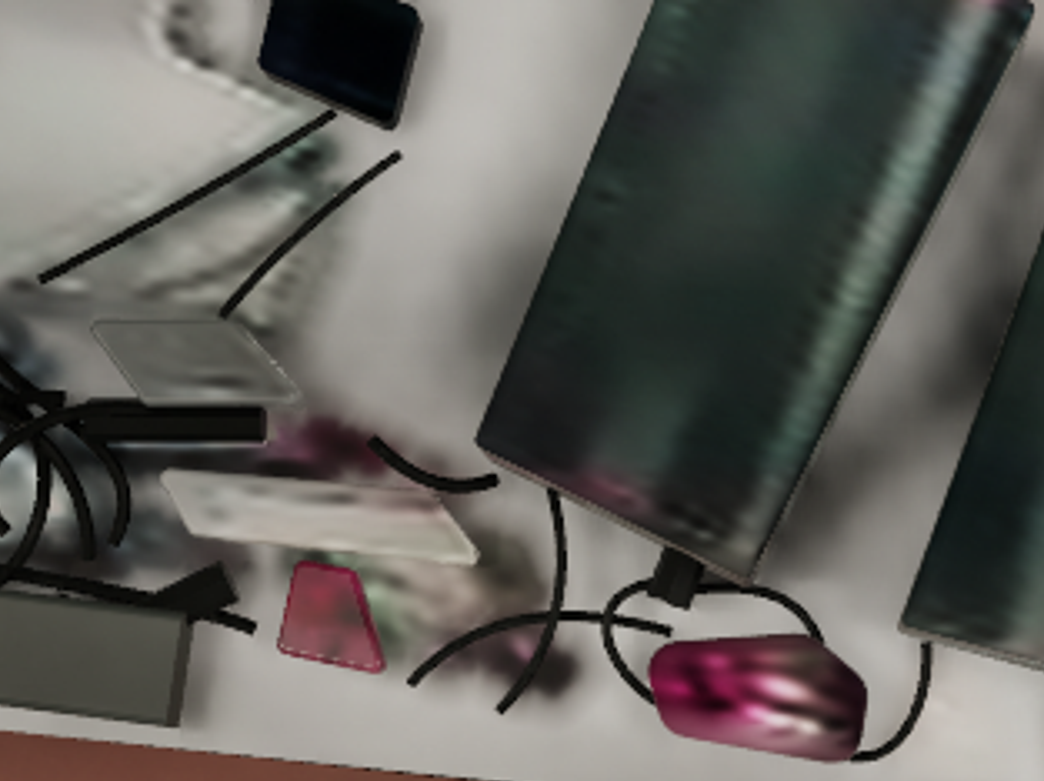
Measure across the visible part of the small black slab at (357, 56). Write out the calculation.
Actual size ≈ 6.1 cm
Edge pixels: (263, 33), (413, 70)
Apparent size = √((413 − 263)² + (70 − 33)²) = 154 px
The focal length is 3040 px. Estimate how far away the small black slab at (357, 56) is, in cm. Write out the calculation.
Depth = focal length × actual size ÷ apparent size = 3040 × 6.1 ÷ 154 = 120.4 cm
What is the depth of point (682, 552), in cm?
116.8
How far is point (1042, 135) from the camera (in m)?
1.21
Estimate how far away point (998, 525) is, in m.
1.14
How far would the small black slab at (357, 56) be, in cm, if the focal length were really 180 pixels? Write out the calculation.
Depth = focal length × actual size ÷ apparent size = 180 × 6.1 ÷ 154 = 7.1 cm
